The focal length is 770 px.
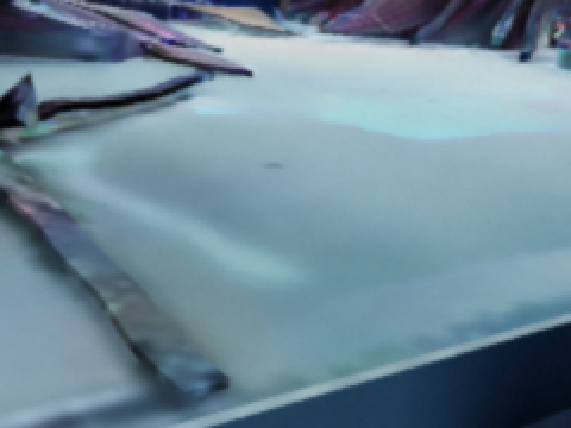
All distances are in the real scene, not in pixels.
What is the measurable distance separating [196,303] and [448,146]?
15.6 cm

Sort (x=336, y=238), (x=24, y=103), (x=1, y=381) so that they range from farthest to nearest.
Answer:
(x=24, y=103) → (x=336, y=238) → (x=1, y=381)

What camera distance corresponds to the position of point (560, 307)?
0.143m

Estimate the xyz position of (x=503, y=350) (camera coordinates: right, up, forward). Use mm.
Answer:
(38, -24, 132)

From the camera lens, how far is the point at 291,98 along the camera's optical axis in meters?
0.332

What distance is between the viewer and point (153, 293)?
0.139 m

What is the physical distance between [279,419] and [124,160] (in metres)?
0.125

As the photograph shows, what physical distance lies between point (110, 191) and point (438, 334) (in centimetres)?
9.5

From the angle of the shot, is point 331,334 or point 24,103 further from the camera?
point 24,103

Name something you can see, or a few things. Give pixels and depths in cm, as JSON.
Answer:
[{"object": "thin grey-brown strip", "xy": [172, 372], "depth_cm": 11.0}]

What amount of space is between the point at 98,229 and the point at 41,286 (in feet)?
0.097

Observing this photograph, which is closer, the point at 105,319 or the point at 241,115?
the point at 105,319

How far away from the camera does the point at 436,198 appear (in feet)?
0.676

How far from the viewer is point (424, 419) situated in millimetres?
127

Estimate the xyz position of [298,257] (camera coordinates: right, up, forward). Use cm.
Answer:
(0.3, -0.9, 15.9)

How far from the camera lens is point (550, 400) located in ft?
0.475

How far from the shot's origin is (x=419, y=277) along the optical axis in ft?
0.503

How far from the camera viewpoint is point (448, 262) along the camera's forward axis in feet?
0.531
